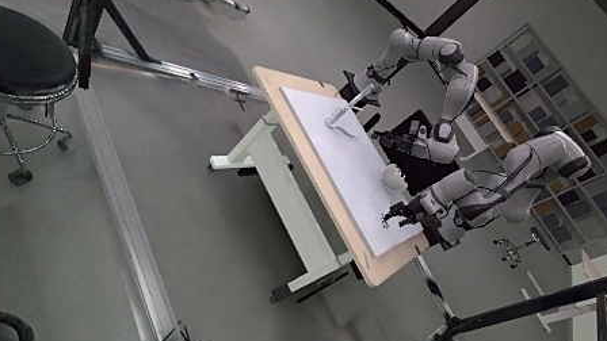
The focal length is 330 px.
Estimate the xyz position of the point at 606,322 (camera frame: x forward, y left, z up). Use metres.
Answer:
(1.400, -1.380, -0.692)

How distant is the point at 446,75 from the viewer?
1585mm

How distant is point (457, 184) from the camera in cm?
110.8

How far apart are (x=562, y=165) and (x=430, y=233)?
26.86 inches

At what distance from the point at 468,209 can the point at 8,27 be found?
4.926ft

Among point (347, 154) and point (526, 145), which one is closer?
point (526, 145)

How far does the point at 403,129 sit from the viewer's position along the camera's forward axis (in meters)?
2.055

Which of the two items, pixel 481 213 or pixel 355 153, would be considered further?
pixel 355 153

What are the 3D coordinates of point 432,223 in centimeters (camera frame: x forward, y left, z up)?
(116.6, -47.6, -19.7)

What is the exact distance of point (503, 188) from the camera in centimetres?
114.3

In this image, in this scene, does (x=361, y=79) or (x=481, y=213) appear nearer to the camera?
(x=481, y=213)

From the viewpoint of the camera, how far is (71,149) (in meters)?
1.289

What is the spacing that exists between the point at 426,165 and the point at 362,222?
92.4 centimetres

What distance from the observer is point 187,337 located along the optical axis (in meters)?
1.144

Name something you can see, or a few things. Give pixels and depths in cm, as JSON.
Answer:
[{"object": "white board", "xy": [362, 199], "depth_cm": 134.0}, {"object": "stool", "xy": [21, 71], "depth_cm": 90.3}]

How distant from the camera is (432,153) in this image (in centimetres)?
137.1

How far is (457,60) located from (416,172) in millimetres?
726

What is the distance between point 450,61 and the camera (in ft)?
4.938
